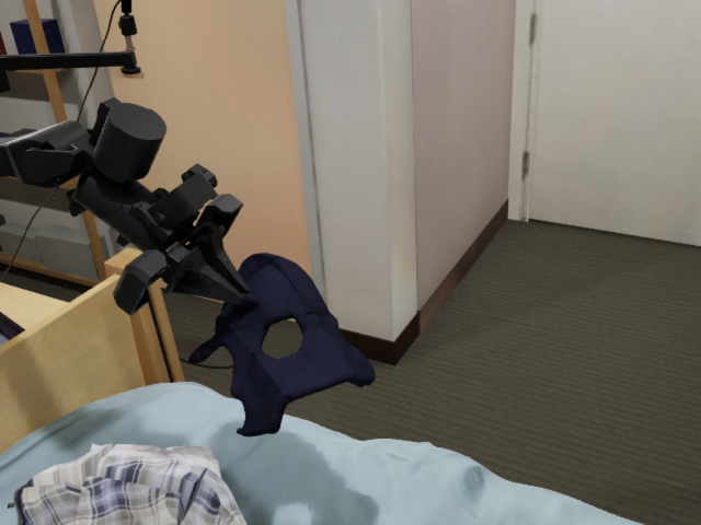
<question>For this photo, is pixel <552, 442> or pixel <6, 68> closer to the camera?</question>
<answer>Closer: pixel <6, 68></answer>
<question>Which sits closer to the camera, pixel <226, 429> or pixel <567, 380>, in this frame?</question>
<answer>pixel <226, 429></answer>
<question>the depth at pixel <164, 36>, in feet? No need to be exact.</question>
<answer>Estimated at 8 ft.</answer>
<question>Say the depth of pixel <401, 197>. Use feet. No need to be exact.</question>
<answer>It's about 8 ft away.</answer>
